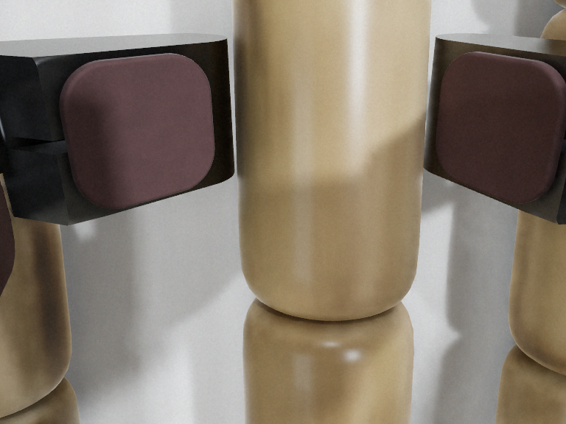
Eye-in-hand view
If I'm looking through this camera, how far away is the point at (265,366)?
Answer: About 127 mm.
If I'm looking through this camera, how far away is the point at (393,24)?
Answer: About 105 mm.
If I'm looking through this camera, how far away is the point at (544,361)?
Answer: About 147 mm.
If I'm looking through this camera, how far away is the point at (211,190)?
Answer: About 180 mm.
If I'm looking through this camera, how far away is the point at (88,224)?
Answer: About 185 mm.
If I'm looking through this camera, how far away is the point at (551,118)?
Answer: About 96 mm.
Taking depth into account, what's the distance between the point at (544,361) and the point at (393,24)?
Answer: About 108 mm.
